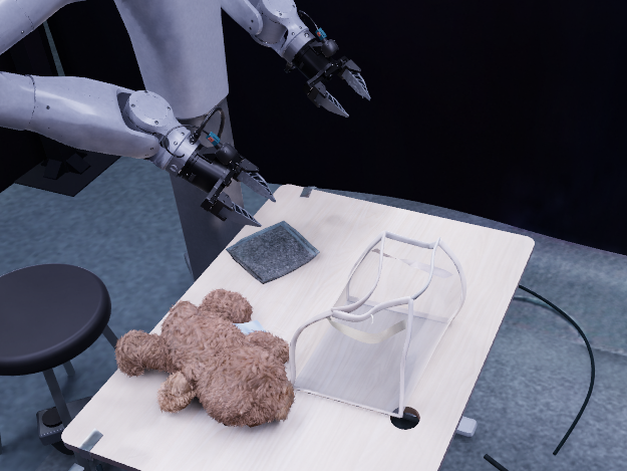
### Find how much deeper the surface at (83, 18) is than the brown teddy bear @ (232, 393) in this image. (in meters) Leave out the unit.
1.71

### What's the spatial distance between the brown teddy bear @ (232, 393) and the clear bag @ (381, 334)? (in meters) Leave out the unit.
0.25

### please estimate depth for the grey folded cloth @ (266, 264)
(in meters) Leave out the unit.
1.61

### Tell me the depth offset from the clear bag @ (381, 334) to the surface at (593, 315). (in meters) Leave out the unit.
1.04

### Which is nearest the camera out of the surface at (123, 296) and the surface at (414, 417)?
surface at (414, 417)

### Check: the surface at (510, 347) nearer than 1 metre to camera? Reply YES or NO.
NO

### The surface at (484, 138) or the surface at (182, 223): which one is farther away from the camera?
surface at (484, 138)

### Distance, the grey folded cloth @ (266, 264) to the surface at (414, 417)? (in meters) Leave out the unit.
0.67

